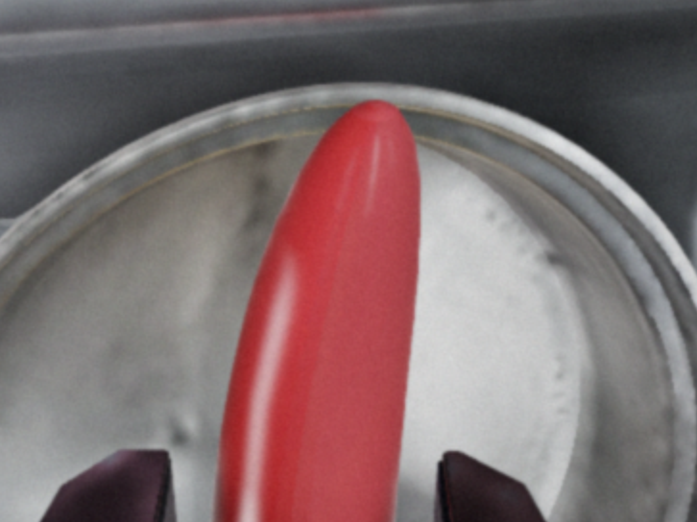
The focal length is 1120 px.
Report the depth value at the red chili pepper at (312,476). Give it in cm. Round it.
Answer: 11 centimetres
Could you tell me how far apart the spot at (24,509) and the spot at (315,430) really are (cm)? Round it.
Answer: 5 centimetres
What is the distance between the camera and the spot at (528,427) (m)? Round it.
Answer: 0.16 metres
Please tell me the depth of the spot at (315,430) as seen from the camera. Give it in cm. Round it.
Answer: 11 centimetres
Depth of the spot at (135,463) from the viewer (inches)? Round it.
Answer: 5 inches
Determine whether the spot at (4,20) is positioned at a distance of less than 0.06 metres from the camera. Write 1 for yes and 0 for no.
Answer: 0
